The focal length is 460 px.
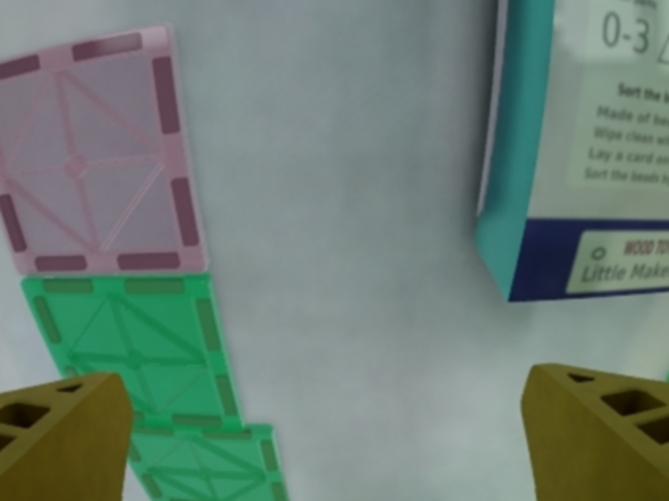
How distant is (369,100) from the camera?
4.60 inches

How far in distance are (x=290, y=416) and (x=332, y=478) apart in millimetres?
51

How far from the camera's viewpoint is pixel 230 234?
136 mm

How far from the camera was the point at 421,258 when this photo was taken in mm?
141

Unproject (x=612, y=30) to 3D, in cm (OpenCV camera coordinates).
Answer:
(6.0, -4.6, 7.7)

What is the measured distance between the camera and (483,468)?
20.1 cm

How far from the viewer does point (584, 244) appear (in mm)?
102

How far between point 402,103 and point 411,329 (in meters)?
0.077

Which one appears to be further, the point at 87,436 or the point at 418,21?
the point at 418,21

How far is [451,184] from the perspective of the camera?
129 millimetres

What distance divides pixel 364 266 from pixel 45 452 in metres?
0.105

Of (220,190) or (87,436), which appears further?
(220,190)

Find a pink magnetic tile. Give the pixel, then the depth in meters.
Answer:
(102,193), 0.121 meters

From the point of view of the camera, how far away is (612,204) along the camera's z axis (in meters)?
0.097

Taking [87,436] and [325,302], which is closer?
[87,436]

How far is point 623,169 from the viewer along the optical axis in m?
0.093

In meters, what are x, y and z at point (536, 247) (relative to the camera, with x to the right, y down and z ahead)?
(0.049, 0.000, 0.102)

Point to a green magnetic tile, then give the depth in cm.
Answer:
(212,473), 18.8 cm

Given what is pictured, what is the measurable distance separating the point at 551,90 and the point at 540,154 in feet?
0.047
